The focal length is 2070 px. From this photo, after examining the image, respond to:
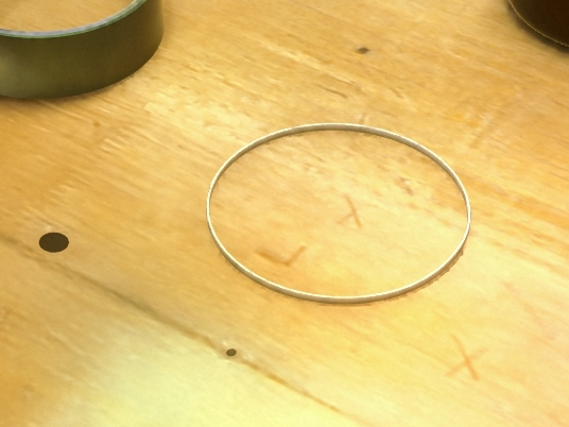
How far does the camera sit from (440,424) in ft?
1.830

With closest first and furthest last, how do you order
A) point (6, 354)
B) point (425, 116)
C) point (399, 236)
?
point (6, 354), point (399, 236), point (425, 116)

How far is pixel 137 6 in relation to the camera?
2.149 ft

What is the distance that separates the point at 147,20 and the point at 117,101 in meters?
0.028

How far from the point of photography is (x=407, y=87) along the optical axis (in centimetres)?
66.7

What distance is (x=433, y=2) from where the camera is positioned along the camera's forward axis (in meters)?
0.702

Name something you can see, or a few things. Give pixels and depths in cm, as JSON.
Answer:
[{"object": "rubber band", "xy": [289, 132], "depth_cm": 64.6}]

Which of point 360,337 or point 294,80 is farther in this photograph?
point 294,80

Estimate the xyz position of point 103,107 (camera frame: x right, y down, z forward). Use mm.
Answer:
(-57, -33, 656)

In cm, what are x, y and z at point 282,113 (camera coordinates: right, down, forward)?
(-0.1, -3.2, 65.6)

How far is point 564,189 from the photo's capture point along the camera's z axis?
63.1cm

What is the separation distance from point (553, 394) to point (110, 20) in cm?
18.7

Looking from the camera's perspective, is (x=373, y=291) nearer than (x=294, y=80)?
Yes

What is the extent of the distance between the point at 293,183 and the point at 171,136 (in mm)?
44

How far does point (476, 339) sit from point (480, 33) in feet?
0.471

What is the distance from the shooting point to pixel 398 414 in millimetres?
560

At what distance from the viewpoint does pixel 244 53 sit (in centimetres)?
67.8

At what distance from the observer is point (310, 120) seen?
65.3 centimetres
